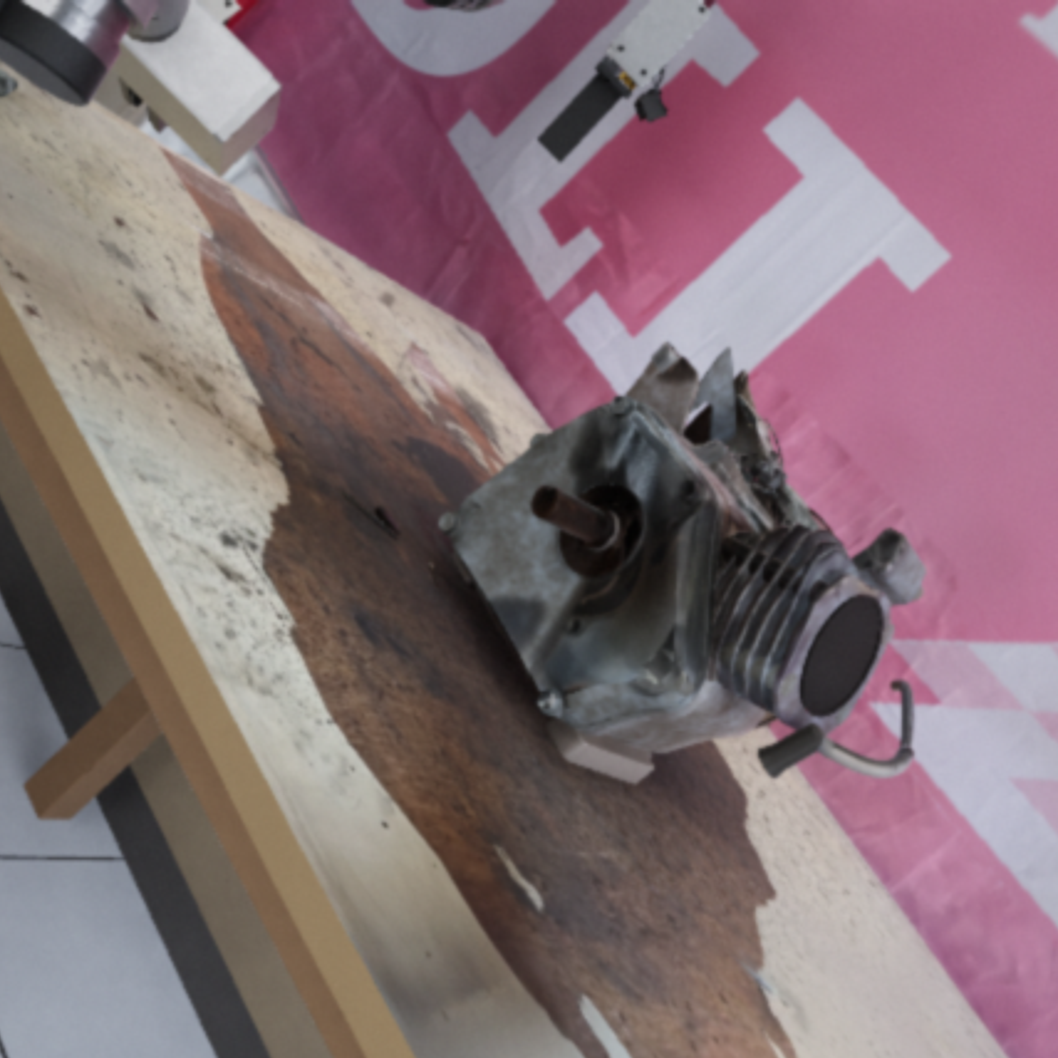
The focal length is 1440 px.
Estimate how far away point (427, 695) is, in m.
0.745
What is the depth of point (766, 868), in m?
0.986
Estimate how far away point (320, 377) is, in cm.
96.7
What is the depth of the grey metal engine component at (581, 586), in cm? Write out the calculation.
Actual span ≈ 14.7 cm
Endpoints: (500, 633), (722, 506)
Apparent span = √((722 - 500)² + (633 - 506)²) = 256 px
Distance from the camera = focal length × actual span / apparent span = 1440 × 14.7 / 256 = 82.7 cm
